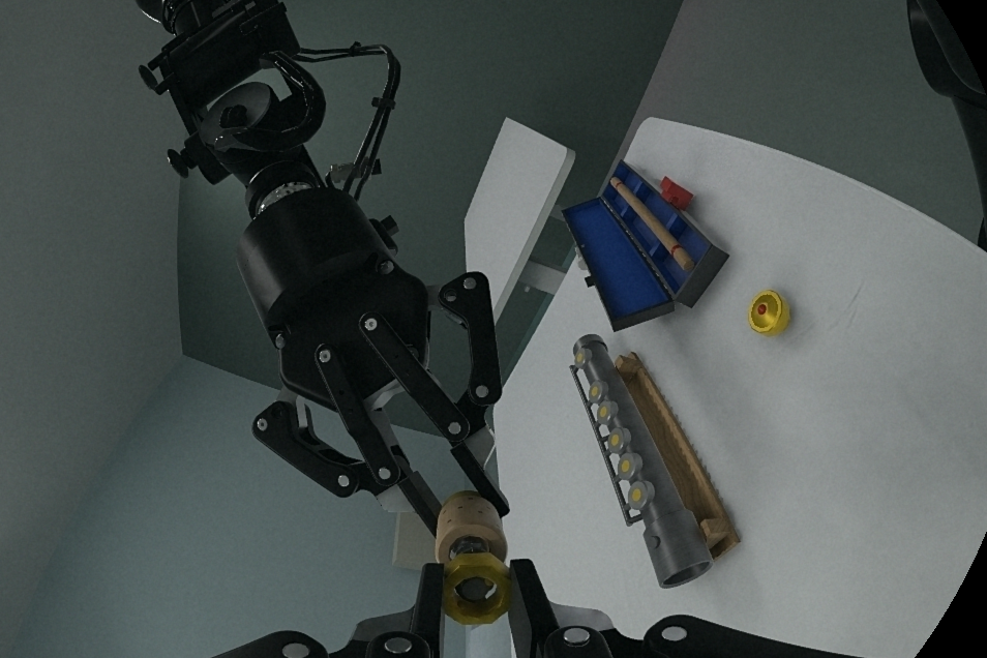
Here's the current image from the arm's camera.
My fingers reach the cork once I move 4 mm left, 14 mm up and 33 mm forward.
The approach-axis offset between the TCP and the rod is 213 mm.
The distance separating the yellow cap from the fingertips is 244 mm.
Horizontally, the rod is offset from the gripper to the right.
